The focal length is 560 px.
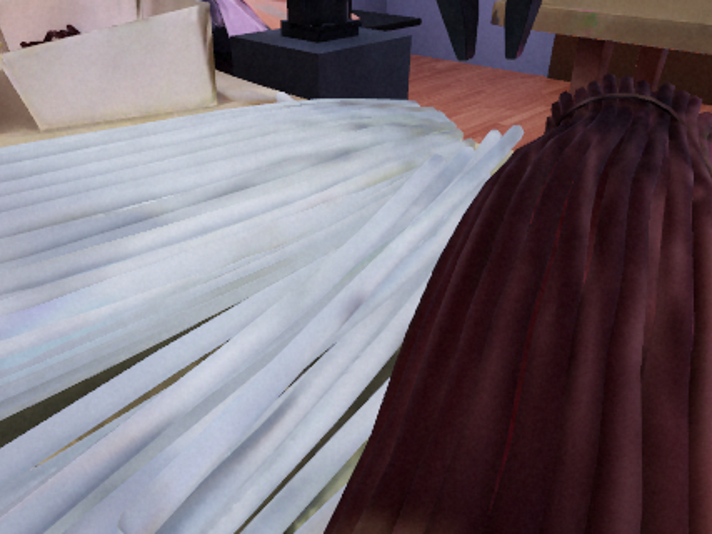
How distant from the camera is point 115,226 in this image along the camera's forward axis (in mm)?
126

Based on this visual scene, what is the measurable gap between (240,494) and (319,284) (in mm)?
50

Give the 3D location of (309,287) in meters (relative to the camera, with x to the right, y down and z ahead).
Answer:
(-0.011, 0.005, 0.132)

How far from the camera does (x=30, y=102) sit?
31.7cm

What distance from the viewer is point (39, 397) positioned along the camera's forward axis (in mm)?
131

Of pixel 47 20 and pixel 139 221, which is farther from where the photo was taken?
pixel 47 20

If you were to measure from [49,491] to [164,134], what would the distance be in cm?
10.2

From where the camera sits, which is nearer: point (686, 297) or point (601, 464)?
point (601, 464)

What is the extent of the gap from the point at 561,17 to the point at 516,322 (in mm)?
974

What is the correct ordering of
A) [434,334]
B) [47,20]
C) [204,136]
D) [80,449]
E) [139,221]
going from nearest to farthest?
1. [434,334]
2. [80,449]
3. [139,221]
4. [204,136]
5. [47,20]

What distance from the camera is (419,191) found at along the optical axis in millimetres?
180

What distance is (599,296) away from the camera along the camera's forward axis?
0.286ft

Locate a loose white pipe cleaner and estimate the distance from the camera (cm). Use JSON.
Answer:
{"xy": [282, 369], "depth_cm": 11.1}

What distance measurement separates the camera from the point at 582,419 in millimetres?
66

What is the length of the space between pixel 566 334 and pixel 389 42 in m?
0.571

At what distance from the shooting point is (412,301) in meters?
0.156

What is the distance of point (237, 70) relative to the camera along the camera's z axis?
62.5 cm

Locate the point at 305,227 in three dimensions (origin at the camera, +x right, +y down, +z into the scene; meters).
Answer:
(-0.014, -0.011, 0.160)
